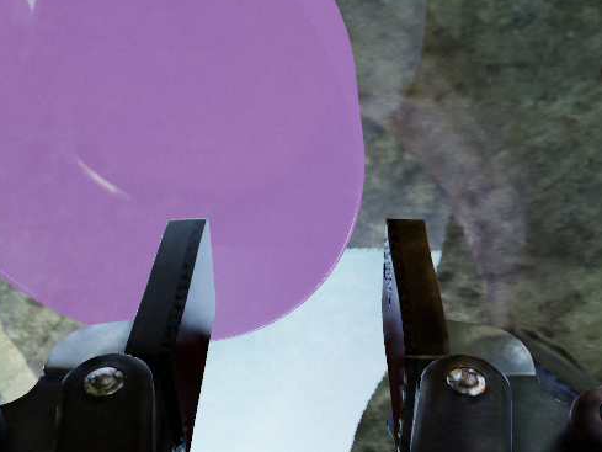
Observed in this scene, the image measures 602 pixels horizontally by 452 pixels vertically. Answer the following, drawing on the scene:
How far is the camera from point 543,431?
9.9 centimetres

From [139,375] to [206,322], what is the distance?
3.7 cm

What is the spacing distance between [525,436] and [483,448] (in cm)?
1.2

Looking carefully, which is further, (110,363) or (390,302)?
(390,302)

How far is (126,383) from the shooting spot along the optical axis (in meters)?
0.100

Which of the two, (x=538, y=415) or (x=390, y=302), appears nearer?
(x=538, y=415)

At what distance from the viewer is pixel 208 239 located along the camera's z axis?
5.51 inches

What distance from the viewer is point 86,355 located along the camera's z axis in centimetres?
11.3

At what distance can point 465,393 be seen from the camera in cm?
9.8

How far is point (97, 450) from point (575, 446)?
58mm

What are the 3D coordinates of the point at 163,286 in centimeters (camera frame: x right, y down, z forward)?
(-2.1, 0.9, 12.1)

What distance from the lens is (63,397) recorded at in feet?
0.323

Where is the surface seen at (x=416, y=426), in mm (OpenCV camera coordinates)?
(14, 24, 93)

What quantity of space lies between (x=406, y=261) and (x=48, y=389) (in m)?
0.058

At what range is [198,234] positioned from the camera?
5.22 inches

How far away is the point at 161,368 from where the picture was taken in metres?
0.109

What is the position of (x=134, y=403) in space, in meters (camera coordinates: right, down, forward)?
(-0.021, 0.022, 0.098)

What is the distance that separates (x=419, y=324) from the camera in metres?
0.113

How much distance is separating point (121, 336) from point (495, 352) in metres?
0.055
